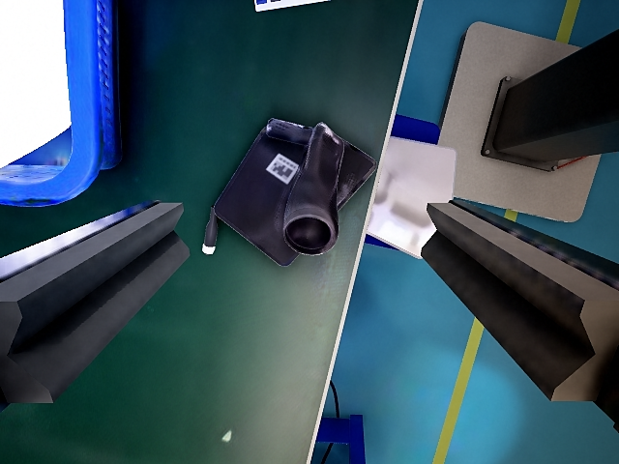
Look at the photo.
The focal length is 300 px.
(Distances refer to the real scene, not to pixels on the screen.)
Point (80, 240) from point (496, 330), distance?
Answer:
approximately 9.2 centimeters
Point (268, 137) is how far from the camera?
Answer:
approximately 24.2 centimeters
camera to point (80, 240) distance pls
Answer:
approximately 6.6 centimeters
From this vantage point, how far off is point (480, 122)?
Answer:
approximately 76.0 centimeters
